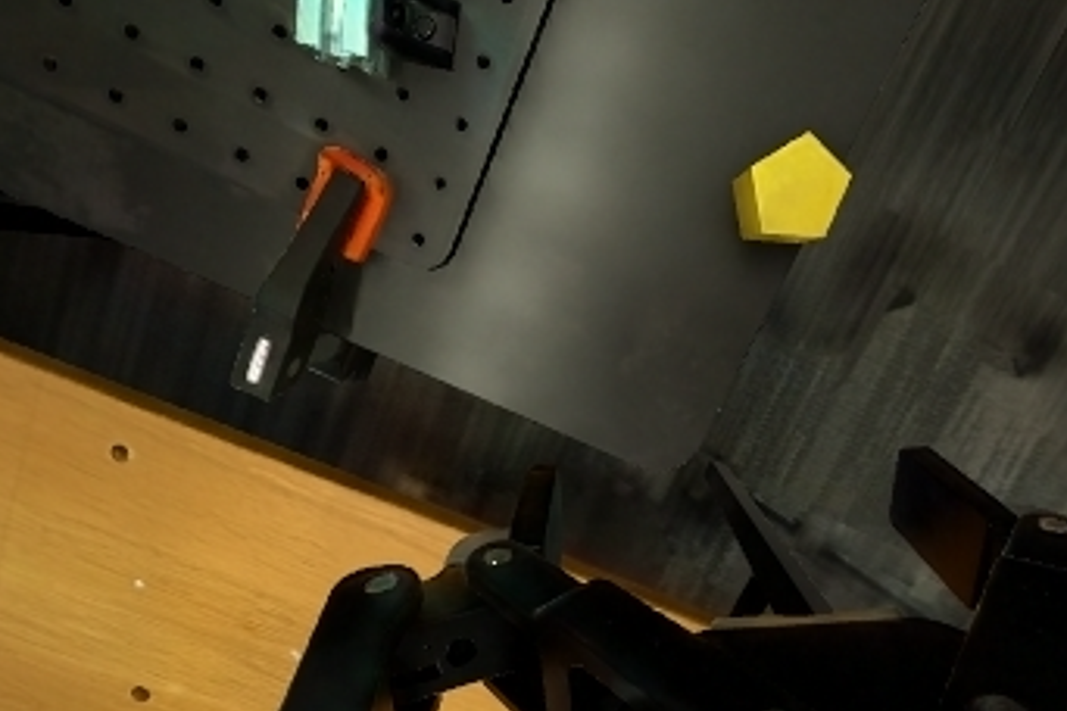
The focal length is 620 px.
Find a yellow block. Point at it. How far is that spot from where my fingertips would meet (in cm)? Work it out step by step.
Where the fingertips would meet: pixel (721, 469), depth ≈ 16.8 cm
Yellow block: pixel (812, 188), depth ≈ 24.2 cm
Ahead = object depth - fingertip depth = 24.2 - 16.8 = 7.4 cm
Right of the fingertips ≈ 4.7 cm
Down from the fingertips ≈ -10.6 cm
Straight-line distance = √(ahead² + right² + down²) = √(7.4² + 4.7² + (-10.6)²) = 13.8 cm
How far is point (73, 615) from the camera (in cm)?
31.5
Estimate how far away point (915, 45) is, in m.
0.92
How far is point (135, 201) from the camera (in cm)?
27.0
